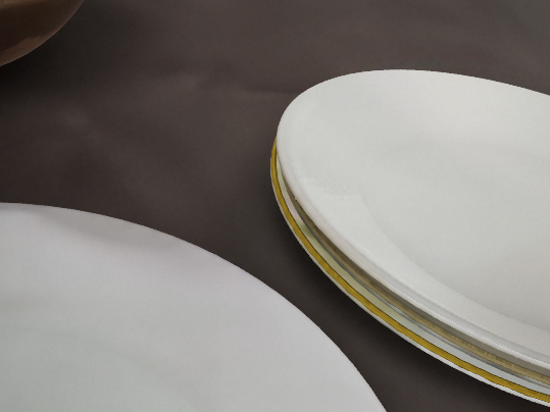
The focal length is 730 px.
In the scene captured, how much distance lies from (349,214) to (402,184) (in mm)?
42

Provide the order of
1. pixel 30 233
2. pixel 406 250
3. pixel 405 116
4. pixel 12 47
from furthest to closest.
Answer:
pixel 405 116, pixel 12 47, pixel 406 250, pixel 30 233

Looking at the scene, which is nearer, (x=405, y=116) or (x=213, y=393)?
(x=213, y=393)

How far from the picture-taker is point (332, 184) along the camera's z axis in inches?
8.97

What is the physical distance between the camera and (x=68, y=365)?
175 millimetres

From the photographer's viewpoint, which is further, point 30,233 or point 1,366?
point 30,233

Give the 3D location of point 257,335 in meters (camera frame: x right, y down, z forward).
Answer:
(-0.004, 0.032, 0.183)

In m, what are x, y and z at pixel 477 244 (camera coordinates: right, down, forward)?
(0.062, 0.012, 0.227)

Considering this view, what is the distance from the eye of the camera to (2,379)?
0.549 feet

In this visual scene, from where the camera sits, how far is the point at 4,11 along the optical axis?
0.231m

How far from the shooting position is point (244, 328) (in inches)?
7.25

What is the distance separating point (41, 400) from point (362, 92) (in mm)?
171

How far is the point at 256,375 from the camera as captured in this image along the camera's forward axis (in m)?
0.176

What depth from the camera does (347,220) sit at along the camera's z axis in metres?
0.209

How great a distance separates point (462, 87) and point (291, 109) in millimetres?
95

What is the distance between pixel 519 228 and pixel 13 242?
0.513 ft

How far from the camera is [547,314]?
20.4 cm

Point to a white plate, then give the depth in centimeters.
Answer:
(514, 236), 23.6 centimeters
